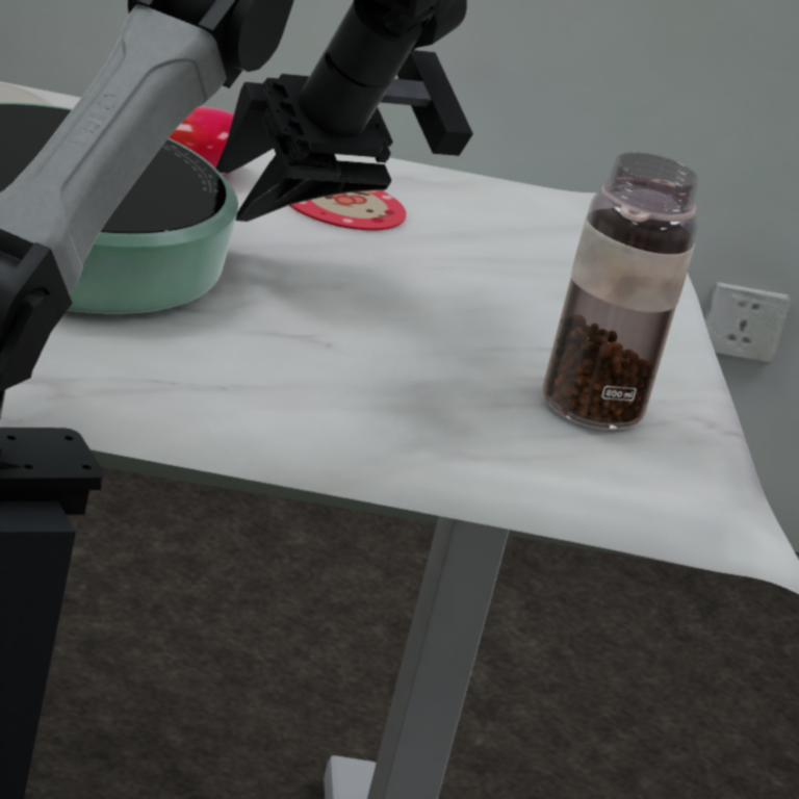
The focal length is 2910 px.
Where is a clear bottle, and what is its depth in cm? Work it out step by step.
Position in the image: (581, 387)
Endpoints: (586, 425), (660, 156)
Size in pixels = sqrt((660 - 586)^2 + (425 - 156)^2) = 279 px
Physical size: about 20.8 cm
Distance = focal length * physical size / size in pixels = 2910 * 20.8 / 279 = 216.9 cm
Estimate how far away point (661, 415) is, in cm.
223.5
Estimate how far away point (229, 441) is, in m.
2.049
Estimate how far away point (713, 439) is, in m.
2.215
